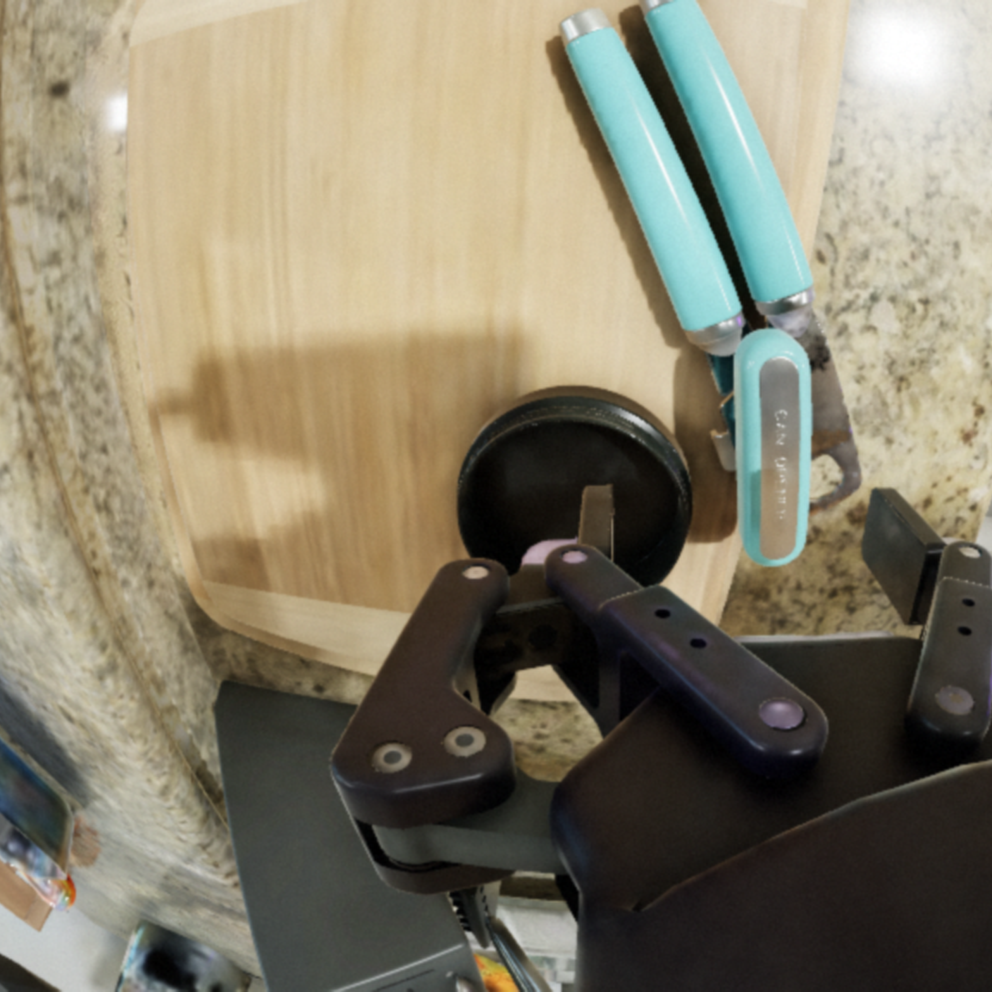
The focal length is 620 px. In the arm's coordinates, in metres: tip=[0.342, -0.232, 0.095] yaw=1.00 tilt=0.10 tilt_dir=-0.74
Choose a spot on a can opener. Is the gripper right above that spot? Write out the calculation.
Can opener: at (794, 403)
Spot straight below the gripper: (707, 405)
Gap right in the picture ≈ 0.023 m
Gap up in the picture ≈ 0.017 m
Picture right, in the arm's axes = (cos(yaw), sin(yaw)) = (cos(1.00), sin(1.00)) = (0.540, 0.841)
Picture up, in the arm's axes = (-sin(yaw), cos(yaw)) = (-0.841, 0.540)
Move = gap right × picture right + gap up × picture up = 0.023 × (0.540, 0.841) + 0.017 × (-0.841, 0.540) = (-0.002, 0.029) m
Goal = tip + move = (0.342, -0.232) + (-0.002, 0.029) = (0.340, -0.203) m
Length of the move = √((-0.002)² + 0.029²) = 0.029 m
Lined up (within 0.02 m)? 0.029 ≥ 0.02, so no
